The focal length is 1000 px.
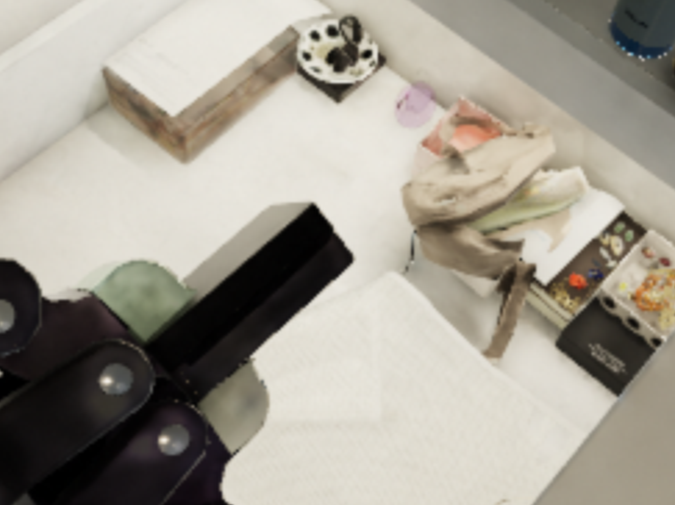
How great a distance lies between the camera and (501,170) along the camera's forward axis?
1.042 metres

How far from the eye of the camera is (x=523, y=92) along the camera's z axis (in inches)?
45.00

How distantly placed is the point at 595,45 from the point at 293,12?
0.665 metres

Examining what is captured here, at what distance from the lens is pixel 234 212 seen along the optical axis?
46.50 inches

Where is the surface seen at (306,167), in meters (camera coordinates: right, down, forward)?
(-0.033, -0.100, 1.218)

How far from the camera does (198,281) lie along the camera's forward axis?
177mm

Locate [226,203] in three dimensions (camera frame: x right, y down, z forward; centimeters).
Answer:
(-12.3, -5.5, 118.6)

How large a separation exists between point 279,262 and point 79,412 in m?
0.040

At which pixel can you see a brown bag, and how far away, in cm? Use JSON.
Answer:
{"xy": [451, 245], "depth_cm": 104.4}

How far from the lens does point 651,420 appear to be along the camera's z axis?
0.423ft

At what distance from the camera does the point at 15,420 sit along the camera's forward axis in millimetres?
151

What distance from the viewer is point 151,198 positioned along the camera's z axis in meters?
1.184

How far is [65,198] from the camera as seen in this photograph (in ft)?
3.861
